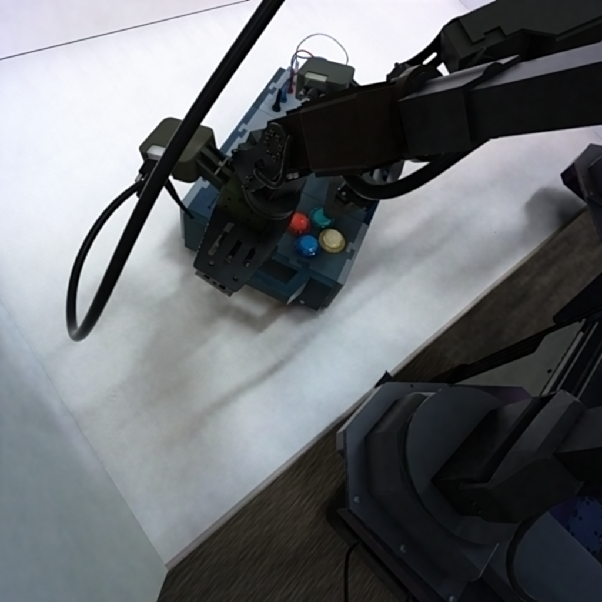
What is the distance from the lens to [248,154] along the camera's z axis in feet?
1.015

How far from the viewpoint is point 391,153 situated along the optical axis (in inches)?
8.30

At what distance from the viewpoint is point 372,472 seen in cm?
38.7

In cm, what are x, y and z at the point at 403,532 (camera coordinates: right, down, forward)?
(9.5, 21.4, 38.6)

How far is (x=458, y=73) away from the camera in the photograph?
187 millimetres

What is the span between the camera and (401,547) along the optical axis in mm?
379

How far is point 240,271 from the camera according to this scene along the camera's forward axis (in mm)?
370

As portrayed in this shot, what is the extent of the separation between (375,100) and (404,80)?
17 millimetres

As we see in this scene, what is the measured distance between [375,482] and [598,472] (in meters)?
0.190

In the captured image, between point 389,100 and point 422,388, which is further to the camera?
point 422,388

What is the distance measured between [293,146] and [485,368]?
928 mm

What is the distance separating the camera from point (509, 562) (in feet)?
0.949

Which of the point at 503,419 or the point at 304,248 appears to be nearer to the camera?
the point at 503,419

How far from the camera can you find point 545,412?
0.939 ft

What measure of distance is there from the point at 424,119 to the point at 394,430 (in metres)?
0.265

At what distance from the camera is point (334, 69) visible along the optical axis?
41.2cm

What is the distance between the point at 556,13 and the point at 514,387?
1.180 feet

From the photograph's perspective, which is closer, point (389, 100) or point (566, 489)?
point (389, 100)

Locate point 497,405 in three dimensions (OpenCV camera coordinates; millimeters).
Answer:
(176, 94, 375)

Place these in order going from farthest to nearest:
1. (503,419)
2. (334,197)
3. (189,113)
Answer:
(334,197) > (503,419) > (189,113)

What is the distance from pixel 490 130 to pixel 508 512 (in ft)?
0.738

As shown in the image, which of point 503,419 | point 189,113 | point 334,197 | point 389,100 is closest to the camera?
point 189,113

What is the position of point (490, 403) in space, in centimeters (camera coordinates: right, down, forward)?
(17.0, 9.2, 37.5)
